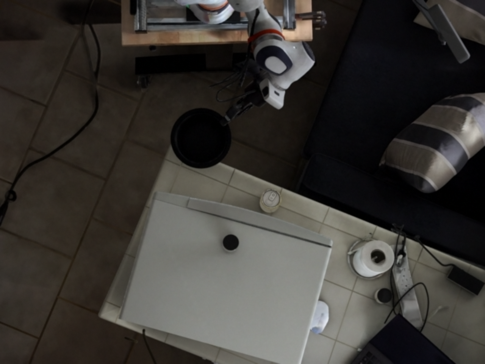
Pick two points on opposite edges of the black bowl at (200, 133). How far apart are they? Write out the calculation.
Real size ≈ 18.1 cm
Edges: (183, 113), (218, 162)
Size in the image = √((218 - 183)² + (162 - 113)²) = 60 px
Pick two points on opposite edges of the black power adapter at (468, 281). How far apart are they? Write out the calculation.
Real size ≈ 10.8 cm
Edges: (449, 271), (481, 289)
Size in the image = √((481 - 449)² + (289 - 271)²) = 37 px
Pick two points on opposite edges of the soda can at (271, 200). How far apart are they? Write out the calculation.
Real size ≈ 6.0 cm
Edges: (260, 197), (279, 203)
Size in the image = √((279 - 260)² + (203 - 197)²) = 20 px
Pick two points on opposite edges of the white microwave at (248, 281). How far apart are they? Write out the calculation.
Real size ≈ 52.5 cm
Edges: (137, 251), (317, 301)
Size in the image = √((317 - 137)² + (301 - 251)²) = 187 px
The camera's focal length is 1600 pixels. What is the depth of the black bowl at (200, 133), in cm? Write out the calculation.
Distance from the camera = focal length · real size / size in the image = 1600 · 18.1 / 60 = 482.7 cm
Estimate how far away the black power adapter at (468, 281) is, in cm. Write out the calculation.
Distance from the camera = focal length · real size / size in the image = 1600 · 10.8 / 37 = 467.0 cm
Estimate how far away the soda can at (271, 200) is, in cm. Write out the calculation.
Distance from the camera = focal length · real size / size in the image = 1600 · 6.0 / 20 = 480.0 cm
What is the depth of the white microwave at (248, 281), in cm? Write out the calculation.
Distance from the camera = focal length · real size / size in the image = 1600 · 52.5 / 187 = 449.2 cm
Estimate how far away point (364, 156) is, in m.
5.33
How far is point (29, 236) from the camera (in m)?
5.73
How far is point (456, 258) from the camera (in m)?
4.81
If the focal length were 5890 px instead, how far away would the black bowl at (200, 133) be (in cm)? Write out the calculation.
Distance from the camera = focal length · real size / size in the image = 5890 · 18.1 / 60 = 1776.8 cm
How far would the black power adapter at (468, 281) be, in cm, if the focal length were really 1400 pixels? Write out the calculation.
Distance from the camera = focal length · real size / size in the image = 1400 · 10.8 / 37 = 408.6 cm
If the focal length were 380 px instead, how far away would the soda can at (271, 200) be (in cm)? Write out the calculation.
Distance from the camera = focal length · real size / size in the image = 380 · 6.0 / 20 = 114.0 cm
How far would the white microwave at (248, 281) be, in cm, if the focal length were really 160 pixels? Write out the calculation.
Distance from the camera = focal length · real size / size in the image = 160 · 52.5 / 187 = 44.9 cm
